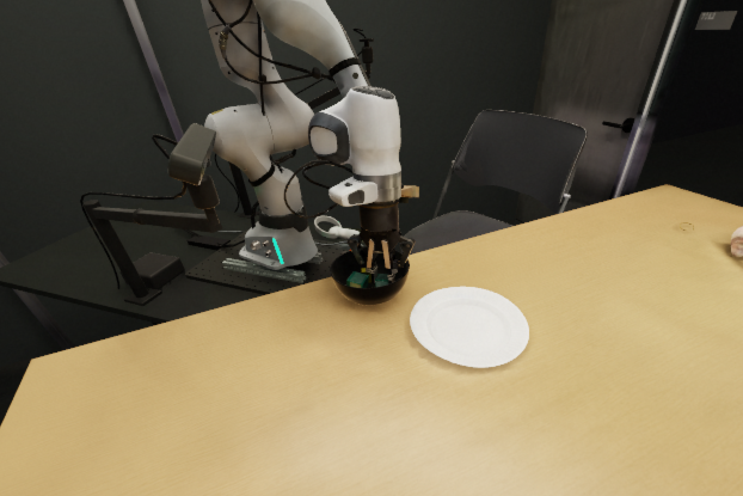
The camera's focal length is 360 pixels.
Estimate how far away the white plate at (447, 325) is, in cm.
66.9
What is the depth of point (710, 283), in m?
0.80
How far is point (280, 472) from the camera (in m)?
0.49
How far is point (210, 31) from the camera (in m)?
0.73
